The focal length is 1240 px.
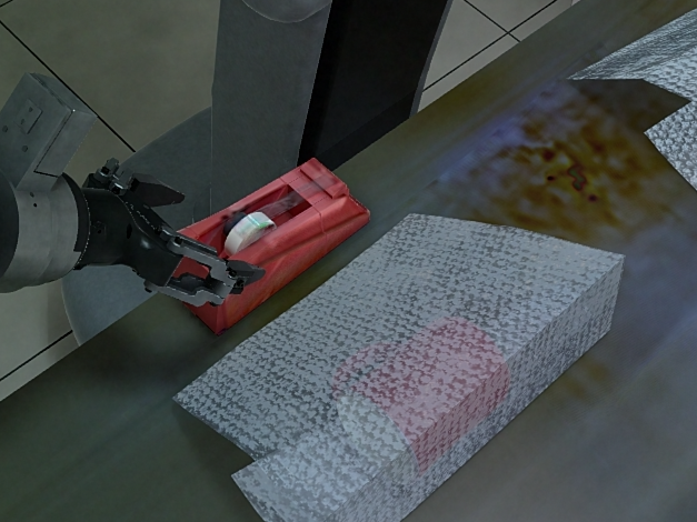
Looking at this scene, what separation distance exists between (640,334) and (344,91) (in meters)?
0.376

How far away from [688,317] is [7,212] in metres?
0.542

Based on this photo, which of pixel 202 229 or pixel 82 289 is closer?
pixel 202 229

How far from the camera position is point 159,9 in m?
2.176

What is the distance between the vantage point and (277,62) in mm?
1115

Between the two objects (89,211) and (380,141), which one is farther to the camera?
(380,141)

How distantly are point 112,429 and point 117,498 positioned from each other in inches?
2.14

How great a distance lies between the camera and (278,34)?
1084mm

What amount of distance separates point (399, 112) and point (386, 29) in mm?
206

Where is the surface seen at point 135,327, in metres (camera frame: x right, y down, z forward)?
(-0.163, 0.051, 0.948)

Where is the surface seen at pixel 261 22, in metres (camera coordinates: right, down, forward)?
(-0.076, -0.210, 1.095)

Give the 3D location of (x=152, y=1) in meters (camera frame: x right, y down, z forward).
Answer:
(-0.344, -0.456, 2.187)

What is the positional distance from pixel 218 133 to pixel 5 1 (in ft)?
3.377

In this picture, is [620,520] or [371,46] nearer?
[620,520]

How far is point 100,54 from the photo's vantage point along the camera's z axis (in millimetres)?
2112

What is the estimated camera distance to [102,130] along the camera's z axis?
6.620 ft

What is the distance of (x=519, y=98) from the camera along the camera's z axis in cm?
109.1

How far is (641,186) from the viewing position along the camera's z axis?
1.039m

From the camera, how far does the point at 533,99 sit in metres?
1.091

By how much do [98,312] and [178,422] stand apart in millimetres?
667

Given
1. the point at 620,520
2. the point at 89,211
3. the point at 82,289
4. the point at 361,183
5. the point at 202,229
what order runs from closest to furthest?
the point at 89,211
the point at 620,520
the point at 202,229
the point at 361,183
the point at 82,289

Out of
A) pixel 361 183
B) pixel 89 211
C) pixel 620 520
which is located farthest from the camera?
pixel 361 183

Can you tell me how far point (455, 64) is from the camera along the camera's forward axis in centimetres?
212.0
